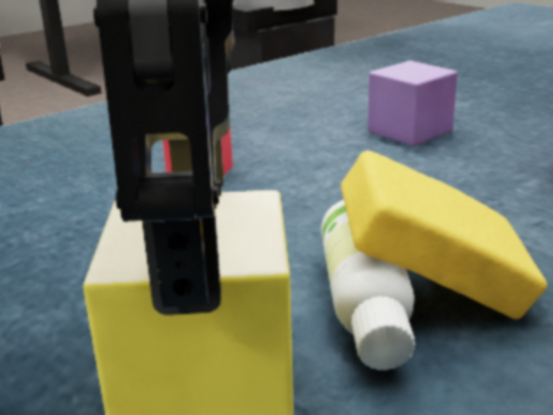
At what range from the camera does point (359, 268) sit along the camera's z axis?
320mm

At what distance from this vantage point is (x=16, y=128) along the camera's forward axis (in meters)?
0.617

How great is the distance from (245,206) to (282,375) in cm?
7.2

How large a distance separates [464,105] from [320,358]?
39.1cm

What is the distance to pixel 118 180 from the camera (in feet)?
0.601

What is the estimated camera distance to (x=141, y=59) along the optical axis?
0.569 ft

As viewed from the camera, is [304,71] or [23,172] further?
[304,71]

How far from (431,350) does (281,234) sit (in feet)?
0.330

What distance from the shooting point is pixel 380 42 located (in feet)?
2.878

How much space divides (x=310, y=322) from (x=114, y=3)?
0.697 feet

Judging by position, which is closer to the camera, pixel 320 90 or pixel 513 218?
pixel 513 218

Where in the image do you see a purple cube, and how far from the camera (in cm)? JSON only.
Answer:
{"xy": [421, 108], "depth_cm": 54.3}

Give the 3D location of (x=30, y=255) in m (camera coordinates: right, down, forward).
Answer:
(-0.142, 0.028, 0.415)

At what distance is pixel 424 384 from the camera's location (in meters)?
0.302

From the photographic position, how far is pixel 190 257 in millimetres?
214

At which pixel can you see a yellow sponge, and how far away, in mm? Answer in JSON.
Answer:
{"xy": [441, 216], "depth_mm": 327}

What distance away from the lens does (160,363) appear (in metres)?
0.263

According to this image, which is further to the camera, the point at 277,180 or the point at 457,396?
the point at 277,180

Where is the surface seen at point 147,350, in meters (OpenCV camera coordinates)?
(-0.047, 0.052, 0.260)
